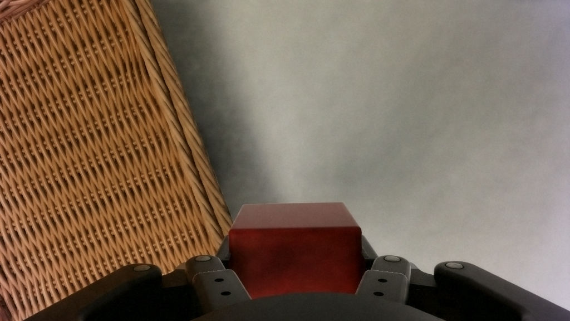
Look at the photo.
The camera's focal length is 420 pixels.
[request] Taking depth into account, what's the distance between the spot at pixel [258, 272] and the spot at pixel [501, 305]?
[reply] 8.1 cm
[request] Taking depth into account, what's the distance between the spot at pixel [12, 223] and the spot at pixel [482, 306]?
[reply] 29.2 cm
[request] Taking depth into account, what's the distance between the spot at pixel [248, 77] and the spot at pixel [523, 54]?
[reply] 18.3 cm
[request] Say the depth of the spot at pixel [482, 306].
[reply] 12.6 cm
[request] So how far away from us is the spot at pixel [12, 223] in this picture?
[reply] 28.5 cm
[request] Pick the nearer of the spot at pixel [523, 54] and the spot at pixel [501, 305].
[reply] the spot at pixel [501, 305]
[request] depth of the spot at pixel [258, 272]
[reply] 15.5 cm
